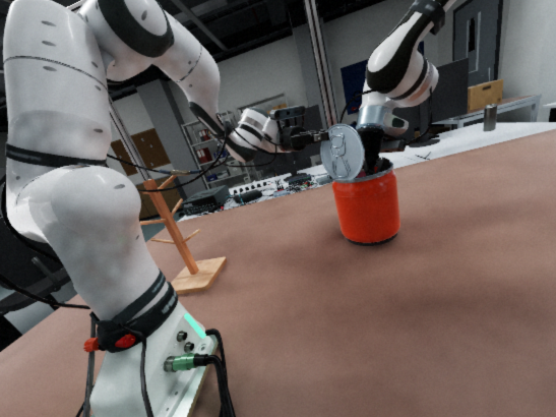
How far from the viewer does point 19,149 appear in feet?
1.045

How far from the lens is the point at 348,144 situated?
0.527m

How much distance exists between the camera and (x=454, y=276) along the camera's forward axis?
0.426 m

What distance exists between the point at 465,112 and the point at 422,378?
74.32 inches

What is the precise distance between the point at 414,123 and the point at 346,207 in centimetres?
139.7

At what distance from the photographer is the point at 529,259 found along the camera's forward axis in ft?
1.337

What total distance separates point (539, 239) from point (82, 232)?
0.836 meters

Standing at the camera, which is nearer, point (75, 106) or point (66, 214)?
point (66, 214)

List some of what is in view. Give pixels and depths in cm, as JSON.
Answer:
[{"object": "large orange can", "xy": [371, 206], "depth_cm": 55.2}, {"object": "wooden mug tree", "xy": [205, 271], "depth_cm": 72.7}]

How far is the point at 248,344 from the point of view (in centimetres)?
43.0

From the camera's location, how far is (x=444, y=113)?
4.926 ft

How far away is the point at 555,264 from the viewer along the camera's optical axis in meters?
0.380

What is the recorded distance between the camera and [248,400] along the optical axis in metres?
0.334

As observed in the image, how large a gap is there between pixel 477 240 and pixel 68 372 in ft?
3.346

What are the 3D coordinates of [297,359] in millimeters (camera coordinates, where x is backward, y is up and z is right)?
(-369, -268, 38)

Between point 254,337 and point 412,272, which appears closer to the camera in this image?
point 254,337

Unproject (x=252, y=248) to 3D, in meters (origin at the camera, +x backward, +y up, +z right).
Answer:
(-0.815, -0.155, -0.088)

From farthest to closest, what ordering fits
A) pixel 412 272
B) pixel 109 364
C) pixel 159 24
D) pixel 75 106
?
pixel 412 272
pixel 159 24
pixel 109 364
pixel 75 106
